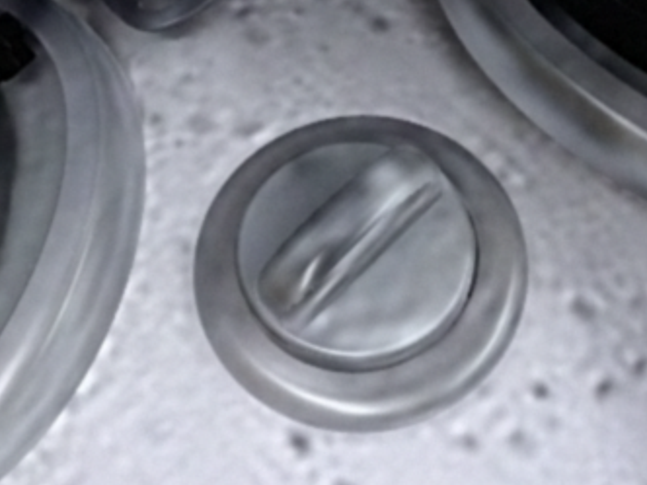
viewer distance to the stove knob at (353, 230):
8 centimeters.
estimated width of the stove knob at (353, 230):
4 centimeters.
